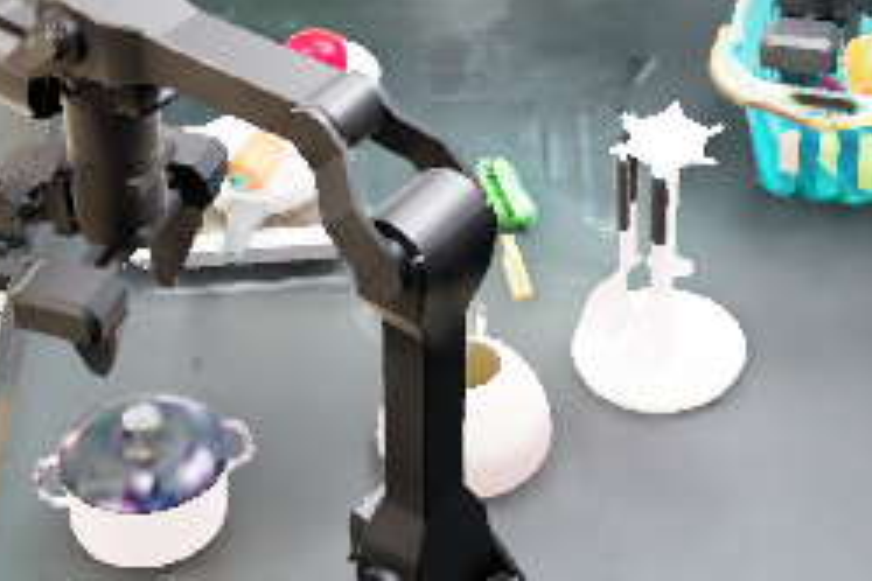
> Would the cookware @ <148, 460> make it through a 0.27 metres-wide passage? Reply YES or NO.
YES
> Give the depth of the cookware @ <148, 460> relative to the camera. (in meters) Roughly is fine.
About 1.9 metres
